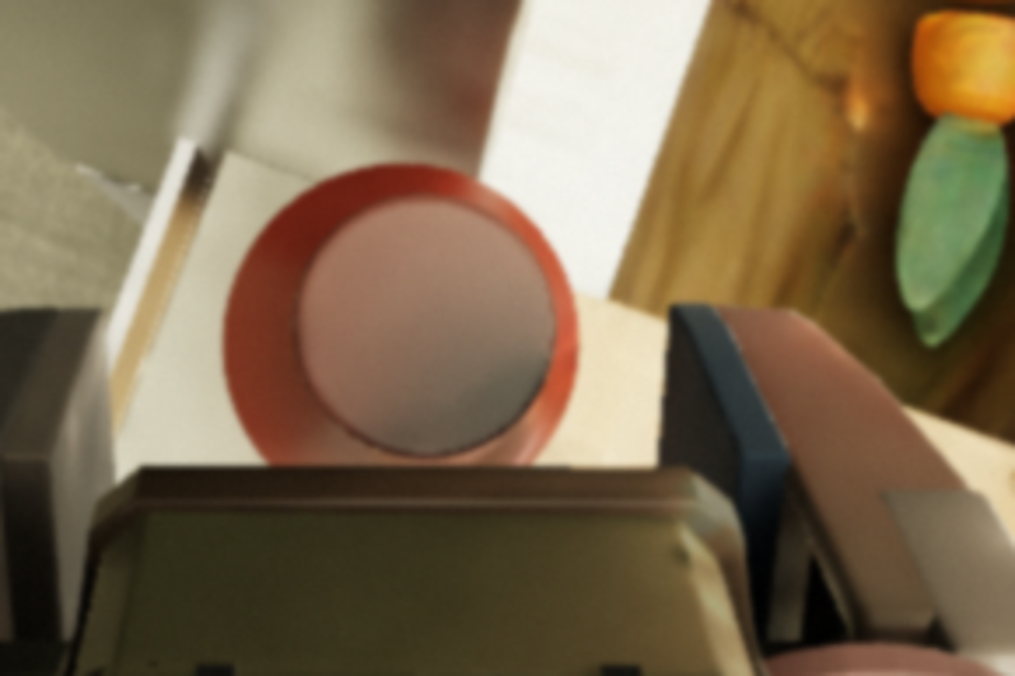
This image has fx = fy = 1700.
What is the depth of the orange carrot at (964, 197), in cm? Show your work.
Real size: about 8.9 cm
Edges: (952, 328), (981, 14)
Size in the image = sqrt((981 - 952)^2 + (328 - 14)^2) = 315 px
Distance from the camera = focal length * real size / size in the image = 1700 * 8.9 / 315 = 48.0 cm
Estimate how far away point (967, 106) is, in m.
0.485
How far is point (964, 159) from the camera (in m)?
0.483
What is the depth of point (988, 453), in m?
0.372
